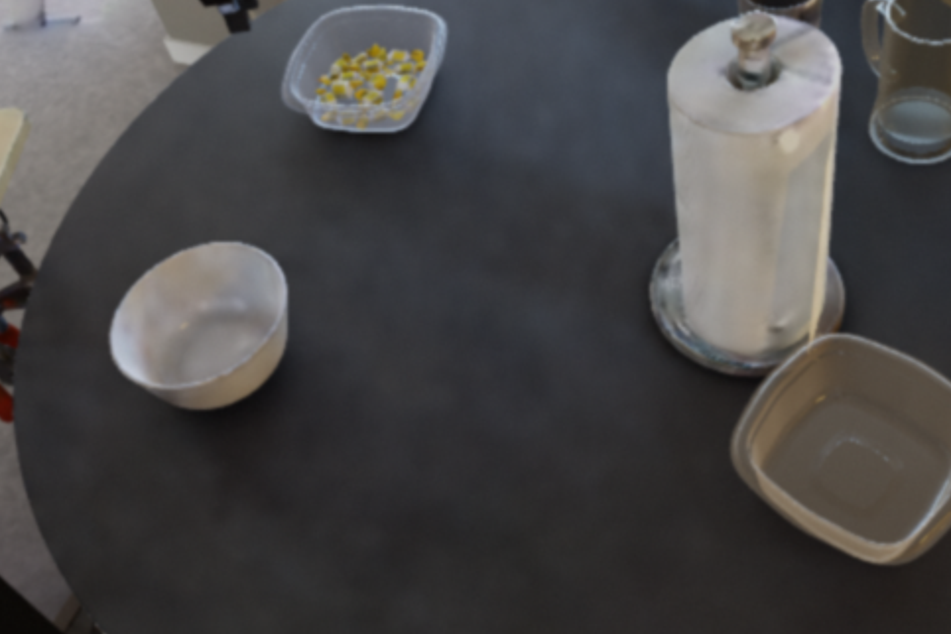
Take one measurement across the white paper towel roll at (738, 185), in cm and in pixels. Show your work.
Real span: about 11.9 cm
Opposite edges: (675, 185), (832, 185)
Span in pixels = 832 - 675 = 157 px
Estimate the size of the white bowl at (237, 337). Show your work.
Real span: about 16.0 cm
Opposite edges: (112, 325), (286, 325)
Span in pixels = 286 - 112 = 174 px
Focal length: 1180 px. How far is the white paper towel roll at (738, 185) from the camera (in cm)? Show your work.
Distance from the camera = focal length * real span / span in pixels = 1180 * 11.9 / 157 = 89.4 cm
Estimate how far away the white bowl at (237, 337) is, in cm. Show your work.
Distance from the camera = focal length * real span / span in pixels = 1180 * 16.0 / 174 = 108.5 cm
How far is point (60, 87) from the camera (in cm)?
262.5
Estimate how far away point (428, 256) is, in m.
1.17
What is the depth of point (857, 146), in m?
1.20
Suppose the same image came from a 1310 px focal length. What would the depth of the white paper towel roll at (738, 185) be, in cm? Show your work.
Distance from the camera = focal length * real span / span in pixels = 1310 * 11.9 / 157 = 99.3 cm
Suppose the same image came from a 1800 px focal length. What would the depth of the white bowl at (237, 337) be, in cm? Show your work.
Distance from the camera = focal length * real span / span in pixels = 1800 * 16.0 / 174 = 165.5 cm
